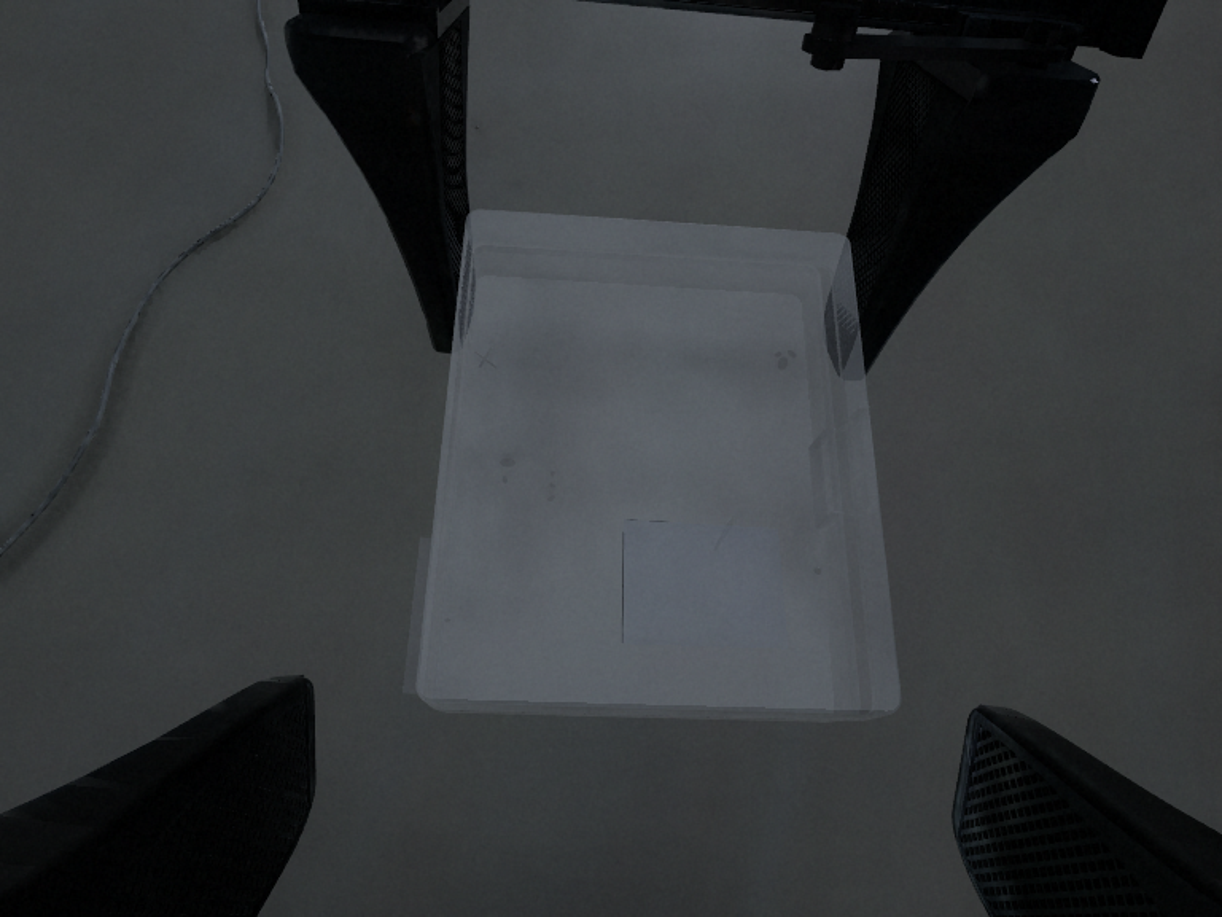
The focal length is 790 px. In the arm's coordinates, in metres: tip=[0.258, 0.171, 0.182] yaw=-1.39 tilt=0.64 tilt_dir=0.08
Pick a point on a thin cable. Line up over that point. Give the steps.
Thin cable: pixel (75, 460)
Where the gripper would land: (589, 760)
Offset right in the picture ≈ -0.168 m
Offset up in the picture ≈ 0.081 m
Picture right, in the arm's axes = (cos(yaw), sin(yaw)) = (cos(-1.39), sin(-1.39)) = (0.180, -0.984)
Picture up, in the arm's axes = (-sin(yaw), cos(yaw)) = (0.984, 0.180)
Move = offset right × picture right + offset up × picture up = -0.168 × (0.180, -0.984) + 0.081 × (0.984, 0.180) = (0.049, 0.180) m
Goal = tip + move = (0.258, 0.171) + (0.049, 0.180) = (0.307, 0.351) m
Distance to move = √(0.049² + 0.180²) = 0.187 m
Lined up before moving (within 0.02 m)? 0.187 ≥ 0.02, so no
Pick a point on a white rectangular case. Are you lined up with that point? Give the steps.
White rectangular case: pixel (572, 484)
Where the gripper would land: (589, 760)
Offset right in the picture ≈ -0.012 m
Offset up in the picture ≈ 0.049 m
Picture right, in the arm's axes = (cos(yaw), sin(yaw)) = (cos(-1.39), sin(-1.39)) = (0.180, -0.984)
Picture up, in the arm's axes = (-sin(yaw), cos(yaw)) = (0.984, 0.180)
Move = offset right × picture right + offset up × picture up = -0.012 × (0.180, -0.984) + 0.049 × (0.984, 0.180) = (0.046, 0.021) m
Goal = tip + move = (0.258, 0.171) + (0.046, 0.021) = (0.304, 0.192) m
Distance to move = √(0.046² + 0.021²) = 0.051 m
Lined up (within 0.02 m)? 0.051 ≥ 0.02, so no
